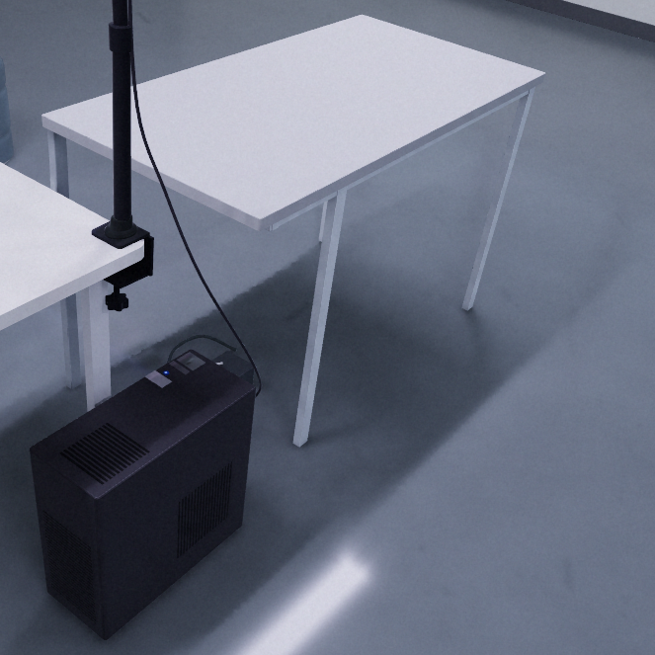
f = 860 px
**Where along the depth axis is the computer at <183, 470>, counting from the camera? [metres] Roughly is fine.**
Maybe 1.6 metres.

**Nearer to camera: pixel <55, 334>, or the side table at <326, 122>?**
The side table at <326, 122> is nearer.

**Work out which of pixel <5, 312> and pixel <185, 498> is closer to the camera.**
Going with pixel <5, 312>.

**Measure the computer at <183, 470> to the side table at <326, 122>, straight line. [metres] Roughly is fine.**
~0.9 metres

